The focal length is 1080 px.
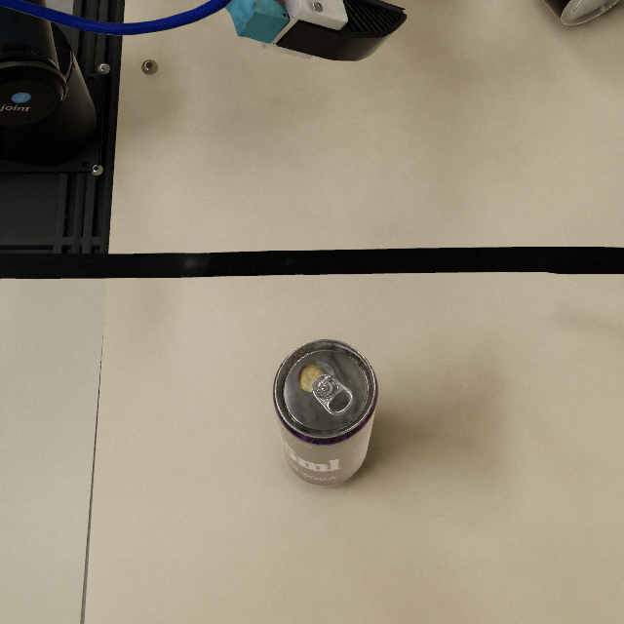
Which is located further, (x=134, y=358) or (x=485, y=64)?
(x=485, y=64)

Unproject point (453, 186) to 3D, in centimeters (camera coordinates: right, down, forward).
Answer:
(10.2, -9.0, 77.6)

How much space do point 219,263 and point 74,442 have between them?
0.157 metres

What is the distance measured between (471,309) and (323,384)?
8.11 inches

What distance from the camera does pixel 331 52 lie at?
608 mm

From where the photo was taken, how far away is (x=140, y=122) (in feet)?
2.608

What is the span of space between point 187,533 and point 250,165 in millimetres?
265

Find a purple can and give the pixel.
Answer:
(336,423)

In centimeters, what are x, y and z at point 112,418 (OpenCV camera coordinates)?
(-13.4, 7.2, 72.7)

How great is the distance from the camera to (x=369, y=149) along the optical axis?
2.578 feet

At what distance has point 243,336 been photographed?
74.3cm

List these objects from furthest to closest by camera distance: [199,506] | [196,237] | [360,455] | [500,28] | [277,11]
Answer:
1. [500,28]
2. [196,237]
3. [199,506]
4. [360,455]
5. [277,11]

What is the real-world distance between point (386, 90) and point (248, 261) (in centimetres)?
16.8

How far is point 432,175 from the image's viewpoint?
0.779 m

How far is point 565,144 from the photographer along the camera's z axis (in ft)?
2.576

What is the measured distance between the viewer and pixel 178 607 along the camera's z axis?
689 mm

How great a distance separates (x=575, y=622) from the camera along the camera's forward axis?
0.683 meters
